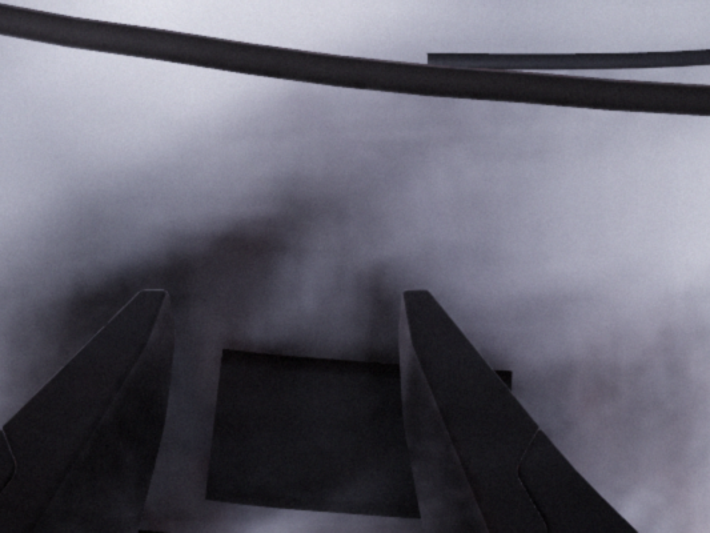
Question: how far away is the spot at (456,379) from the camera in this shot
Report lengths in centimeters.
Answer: 9.4 cm

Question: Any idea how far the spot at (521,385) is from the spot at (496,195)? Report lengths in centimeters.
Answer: 3.9 cm

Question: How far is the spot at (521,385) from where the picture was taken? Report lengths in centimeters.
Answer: 14.9 cm

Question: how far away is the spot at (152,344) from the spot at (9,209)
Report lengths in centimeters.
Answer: 6.9 cm

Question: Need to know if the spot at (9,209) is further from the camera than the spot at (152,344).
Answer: yes

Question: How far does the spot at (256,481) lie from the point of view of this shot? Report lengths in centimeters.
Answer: 14.4 cm

